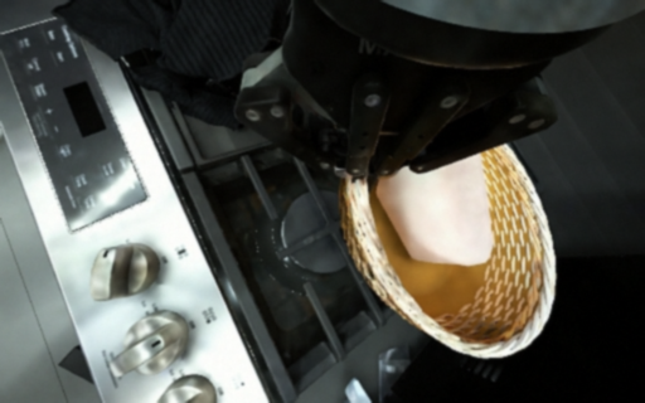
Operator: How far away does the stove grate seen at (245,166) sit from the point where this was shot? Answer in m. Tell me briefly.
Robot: Roughly 0.255 metres from the viewpoint.
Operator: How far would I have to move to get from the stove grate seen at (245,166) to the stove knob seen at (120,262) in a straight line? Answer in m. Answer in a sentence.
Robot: It comes to 0.143 metres.
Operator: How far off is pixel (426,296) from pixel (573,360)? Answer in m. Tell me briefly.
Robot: roughly 0.166 metres
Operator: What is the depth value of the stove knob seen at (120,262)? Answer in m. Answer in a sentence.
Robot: It's 0.197 metres away.
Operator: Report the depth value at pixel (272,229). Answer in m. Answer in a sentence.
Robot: It's 0.296 metres away.
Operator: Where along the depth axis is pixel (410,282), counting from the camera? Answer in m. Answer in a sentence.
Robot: Pixel (410,282) sits about 0.223 metres away.
